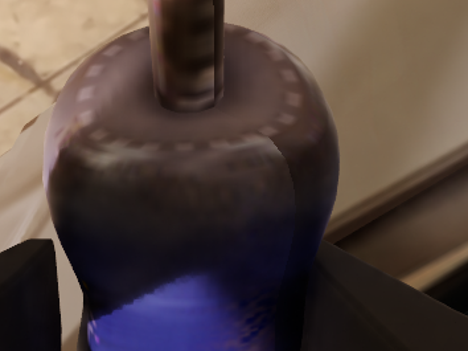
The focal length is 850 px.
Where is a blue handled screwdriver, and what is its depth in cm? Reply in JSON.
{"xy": [165, 184], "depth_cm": 6.2}
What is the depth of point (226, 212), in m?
0.064
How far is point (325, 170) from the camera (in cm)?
6.5
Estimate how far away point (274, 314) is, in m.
0.079
